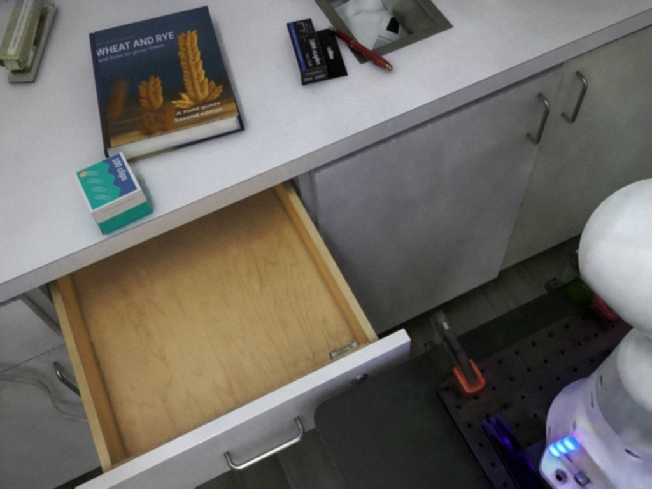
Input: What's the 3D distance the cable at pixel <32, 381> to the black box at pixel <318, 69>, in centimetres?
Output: 64.7
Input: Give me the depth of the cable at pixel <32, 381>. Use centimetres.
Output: 103.3
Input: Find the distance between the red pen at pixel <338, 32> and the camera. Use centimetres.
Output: 105.2
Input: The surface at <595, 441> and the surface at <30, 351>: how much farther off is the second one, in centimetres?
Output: 36.4
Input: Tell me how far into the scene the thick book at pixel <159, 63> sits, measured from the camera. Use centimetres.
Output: 100.2
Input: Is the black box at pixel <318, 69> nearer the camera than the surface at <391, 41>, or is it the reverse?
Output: black box at pixel <318, 69>
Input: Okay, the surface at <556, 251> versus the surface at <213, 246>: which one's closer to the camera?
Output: surface at <213, 246>
